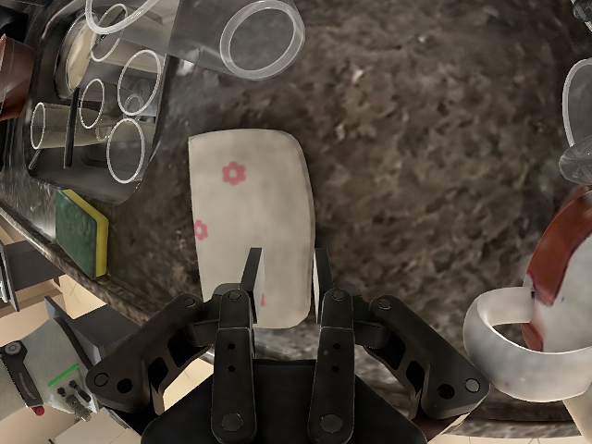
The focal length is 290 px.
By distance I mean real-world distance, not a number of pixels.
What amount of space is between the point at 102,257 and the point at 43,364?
28.6 centimetres

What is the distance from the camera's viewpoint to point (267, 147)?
0.178 meters

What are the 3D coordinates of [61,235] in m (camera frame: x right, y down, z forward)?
(-0.311, 0.018, 0.289)

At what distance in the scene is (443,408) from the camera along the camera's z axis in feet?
0.209

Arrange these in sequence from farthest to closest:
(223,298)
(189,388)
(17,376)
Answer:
(189,388), (17,376), (223,298)

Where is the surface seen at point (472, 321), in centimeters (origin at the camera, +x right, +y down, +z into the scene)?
(6.3, 3.5, 8.4)

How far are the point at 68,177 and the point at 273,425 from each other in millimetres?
517

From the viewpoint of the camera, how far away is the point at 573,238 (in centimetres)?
7.3

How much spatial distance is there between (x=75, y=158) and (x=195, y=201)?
50.1 centimetres

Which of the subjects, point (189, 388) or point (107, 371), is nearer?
point (107, 371)

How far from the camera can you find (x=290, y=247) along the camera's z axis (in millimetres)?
184

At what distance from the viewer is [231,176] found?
0.626 feet

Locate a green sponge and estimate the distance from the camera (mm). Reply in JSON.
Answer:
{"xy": [86, 248], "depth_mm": 265}

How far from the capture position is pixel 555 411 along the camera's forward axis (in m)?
0.141

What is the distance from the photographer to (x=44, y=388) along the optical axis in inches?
11.43

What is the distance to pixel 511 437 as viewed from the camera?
5.69 inches

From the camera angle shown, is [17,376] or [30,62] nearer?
[17,376]

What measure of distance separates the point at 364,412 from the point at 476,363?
0.136 feet
